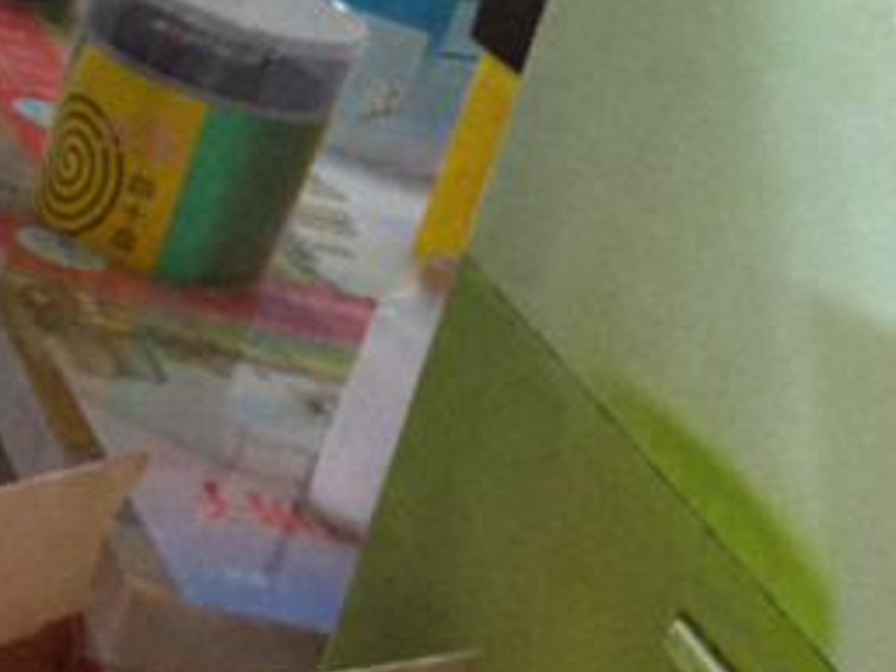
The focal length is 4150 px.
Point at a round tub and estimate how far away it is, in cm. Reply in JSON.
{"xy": [229, 173], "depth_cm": 195.3}
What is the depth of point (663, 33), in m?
1.43
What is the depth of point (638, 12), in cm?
144.5
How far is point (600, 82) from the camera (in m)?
1.46
